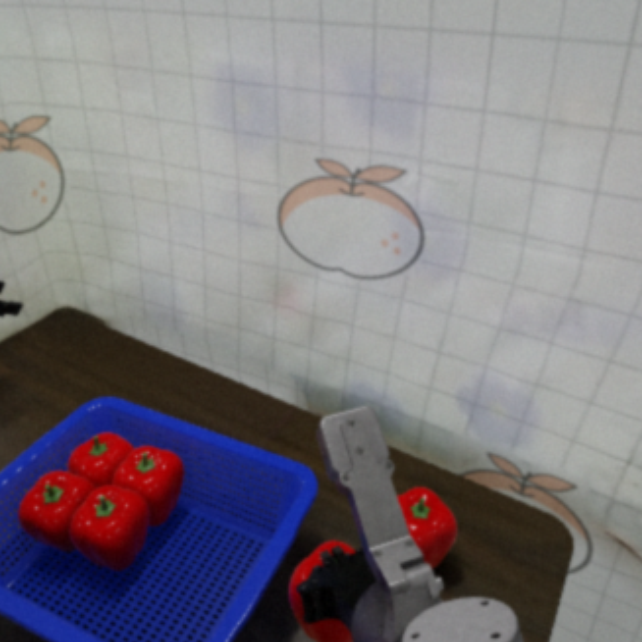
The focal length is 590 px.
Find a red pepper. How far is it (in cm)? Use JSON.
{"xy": [114, 515], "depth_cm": 66.3}
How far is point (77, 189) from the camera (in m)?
1.011
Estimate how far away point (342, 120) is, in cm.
75.9
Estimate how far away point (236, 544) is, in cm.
72.9
